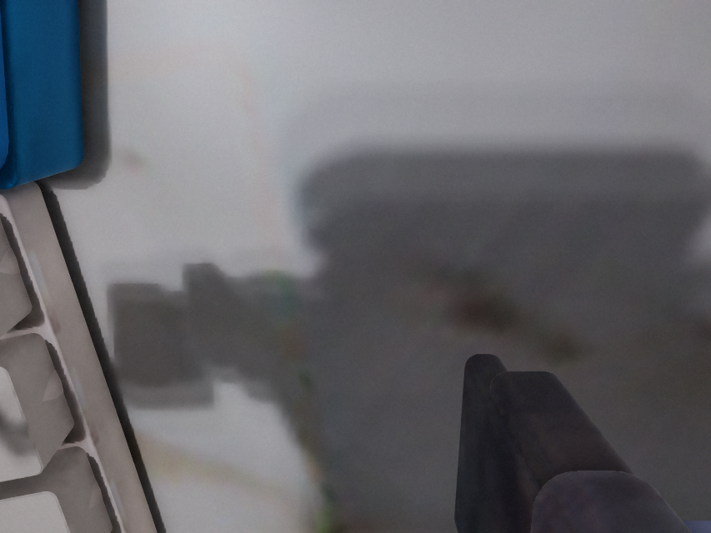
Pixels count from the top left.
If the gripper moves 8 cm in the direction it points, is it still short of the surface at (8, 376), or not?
nope
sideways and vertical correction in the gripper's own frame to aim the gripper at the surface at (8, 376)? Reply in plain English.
To center the surface at (8, 376) on the tool axis, the gripper moves 5.3 cm left and 1.7 cm down.
